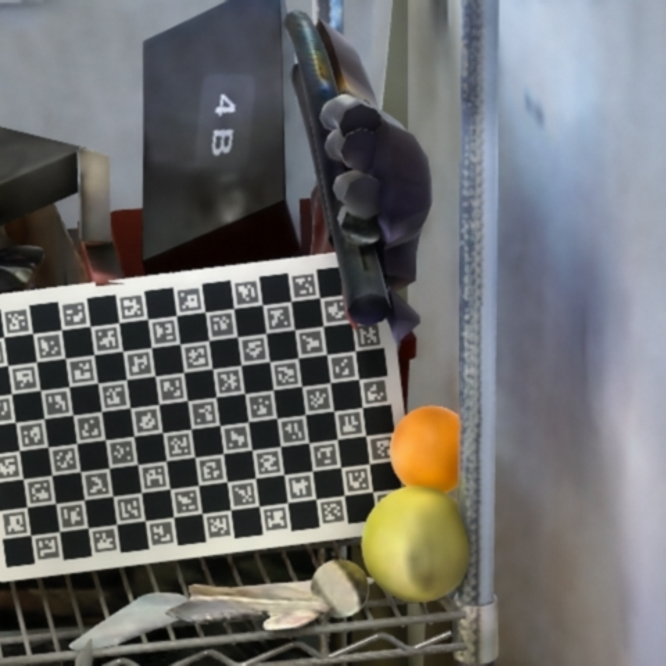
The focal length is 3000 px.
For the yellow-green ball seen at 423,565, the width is 0.07 meters.
